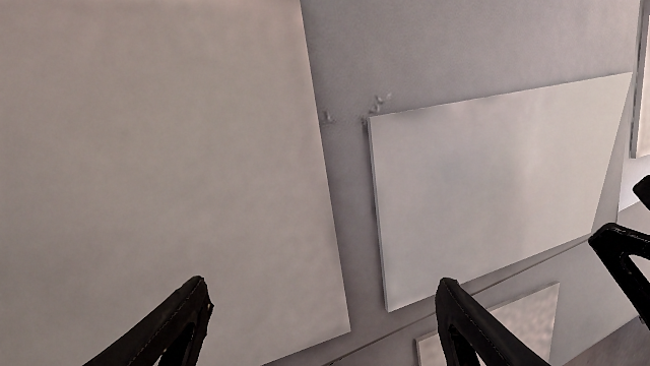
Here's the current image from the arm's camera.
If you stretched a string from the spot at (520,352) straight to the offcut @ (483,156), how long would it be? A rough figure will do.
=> Around 16cm
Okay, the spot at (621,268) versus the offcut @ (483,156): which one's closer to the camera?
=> The spot at (621,268)
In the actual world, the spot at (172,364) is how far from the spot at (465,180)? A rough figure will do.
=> Around 20cm
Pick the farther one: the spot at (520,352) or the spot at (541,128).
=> The spot at (541,128)
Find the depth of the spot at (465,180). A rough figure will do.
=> Around 20cm
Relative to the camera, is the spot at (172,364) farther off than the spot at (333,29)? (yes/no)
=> No
